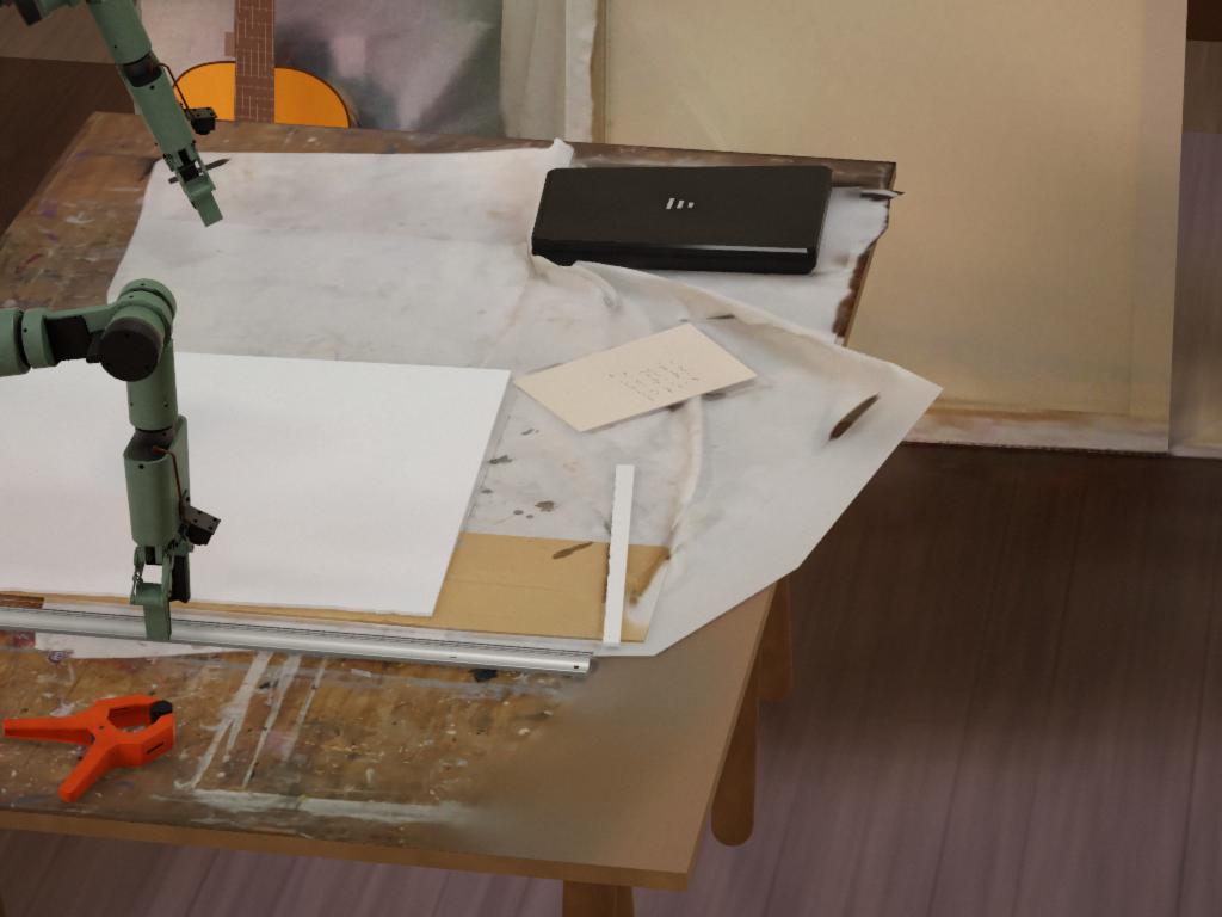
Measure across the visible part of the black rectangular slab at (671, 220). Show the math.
Real span ≈ 33.4 cm
Edge pixels: (536, 220), (825, 220)
Apparent span = 825 - 536 = 289 px
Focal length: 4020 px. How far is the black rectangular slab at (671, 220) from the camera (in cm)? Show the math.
Depth = focal length · real span / apparent span = 4020 · 33.4 / 289 = 464.6 cm
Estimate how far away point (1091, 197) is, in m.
5.634
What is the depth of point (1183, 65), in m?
5.552
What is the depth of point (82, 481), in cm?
418.1
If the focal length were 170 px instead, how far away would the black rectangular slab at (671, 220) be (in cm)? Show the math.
Depth = focal length · real span / apparent span = 170 · 33.4 / 289 = 19.6 cm
